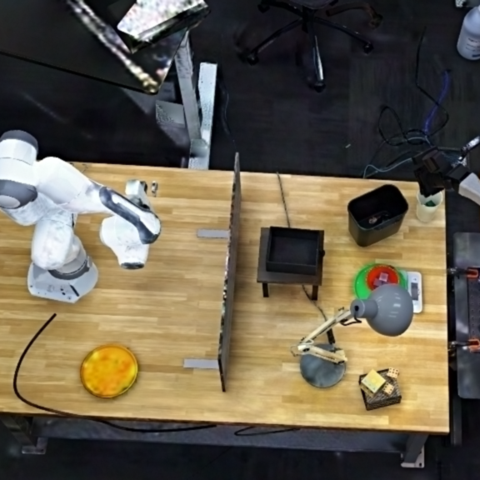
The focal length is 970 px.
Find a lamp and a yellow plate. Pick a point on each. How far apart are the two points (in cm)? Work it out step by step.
Lamp: at (324, 372), depth ≈ 309.2 cm
Yellow plate: at (107, 378), depth ≈ 302.9 cm
Difference in the image plane ≈ 67.7 cm
Depth difference = 309.2 − 302.9 = 6.3 cm
Straight-line distance = √(difference in the image plane² + depth difference²) = √(67.7² + 6.3²) = 68.0 cm
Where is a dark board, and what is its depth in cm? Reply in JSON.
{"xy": [222, 355], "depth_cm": 286.4}
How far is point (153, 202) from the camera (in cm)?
334.7
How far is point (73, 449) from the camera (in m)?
3.652
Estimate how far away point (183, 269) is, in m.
3.238
